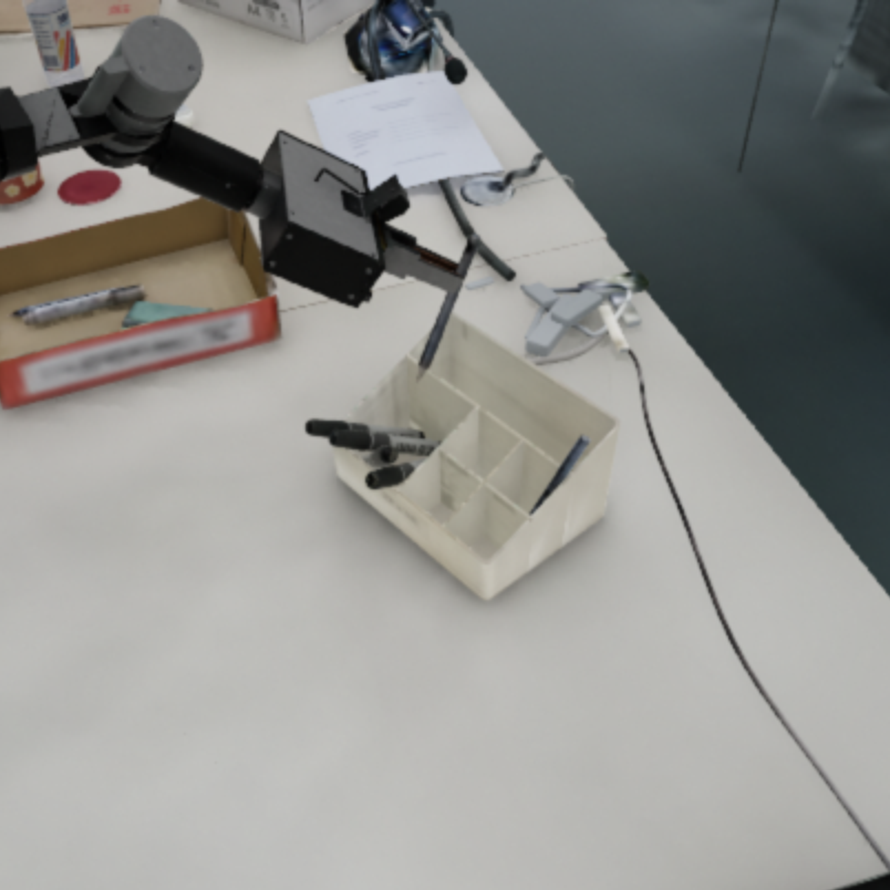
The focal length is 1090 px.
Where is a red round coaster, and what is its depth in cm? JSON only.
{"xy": [76, 195], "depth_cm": 151.8}
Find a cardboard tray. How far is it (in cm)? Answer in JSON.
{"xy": [164, 260], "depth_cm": 139.0}
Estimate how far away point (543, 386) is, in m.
1.01
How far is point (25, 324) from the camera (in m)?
1.31
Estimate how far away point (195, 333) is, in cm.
122.2
